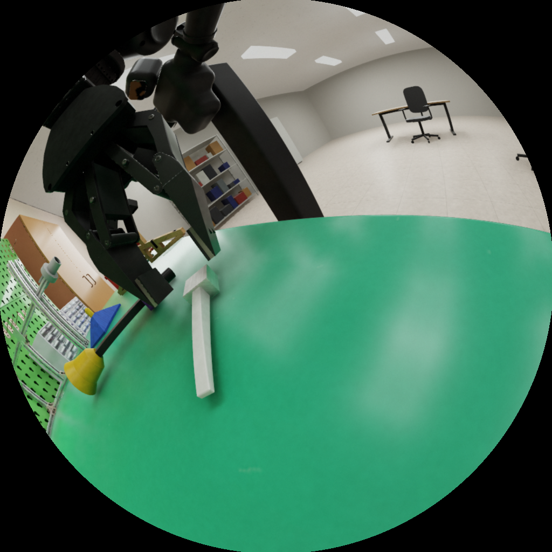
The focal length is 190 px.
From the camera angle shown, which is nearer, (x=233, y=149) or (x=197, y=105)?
(x=197, y=105)

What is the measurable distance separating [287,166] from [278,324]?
76.0 centimetres

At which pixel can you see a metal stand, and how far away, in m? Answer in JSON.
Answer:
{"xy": [70, 335], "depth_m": 0.314}

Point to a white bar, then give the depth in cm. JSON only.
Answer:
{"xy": [201, 284], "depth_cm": 10.4}

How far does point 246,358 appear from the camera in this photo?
6.5 centimetres

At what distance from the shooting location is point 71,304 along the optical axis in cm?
70.1

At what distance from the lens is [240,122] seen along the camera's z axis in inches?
20.74

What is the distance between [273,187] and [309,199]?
0.17m

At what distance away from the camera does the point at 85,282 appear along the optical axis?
3.760 feet

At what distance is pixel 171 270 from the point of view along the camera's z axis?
0.607 ft

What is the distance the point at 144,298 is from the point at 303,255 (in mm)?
92

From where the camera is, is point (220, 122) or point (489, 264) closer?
point (489, 264)

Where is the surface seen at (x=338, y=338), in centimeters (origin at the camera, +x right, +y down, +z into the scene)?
(1.9, 1.9, 5.3)

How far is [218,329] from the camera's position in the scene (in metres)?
0.09

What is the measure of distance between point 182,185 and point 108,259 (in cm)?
6.0

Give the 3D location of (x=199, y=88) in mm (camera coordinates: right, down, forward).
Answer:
(-248, -611, 372)

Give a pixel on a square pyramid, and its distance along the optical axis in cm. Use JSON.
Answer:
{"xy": [102, 319], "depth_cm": 27.8}

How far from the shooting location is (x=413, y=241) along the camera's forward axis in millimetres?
61

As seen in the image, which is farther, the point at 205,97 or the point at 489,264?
the point at 205,97

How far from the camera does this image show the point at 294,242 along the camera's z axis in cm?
10.7
